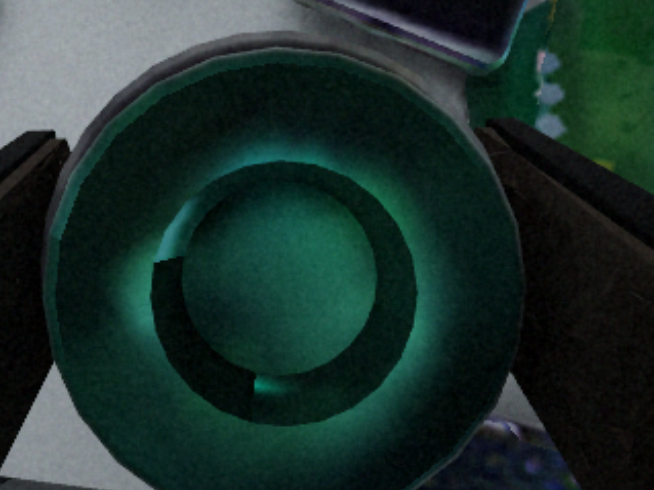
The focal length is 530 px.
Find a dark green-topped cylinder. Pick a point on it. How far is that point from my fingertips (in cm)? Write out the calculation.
Where the fingertips would meet: at (270, 208), depth: about 8.2 cm
Dark green-topped cylinder: at (263, 345), depth: about 5.6 cm
Ahead = object depth - fingertip depth = 5.6 - 8.2 = -2.6 cm
Right of the fingertips: about -0.2 cm
Down from the fingertips: about 1.5 cm
Total distance = sqrt(ahead^2 + right^2 + down^2) = sqrt((-2.6)^2 + (-0.2)^2 + 1.5^2) = 3.0 cm
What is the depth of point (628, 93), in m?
0.17
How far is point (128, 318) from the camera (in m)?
0.05
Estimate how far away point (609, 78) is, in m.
0.17
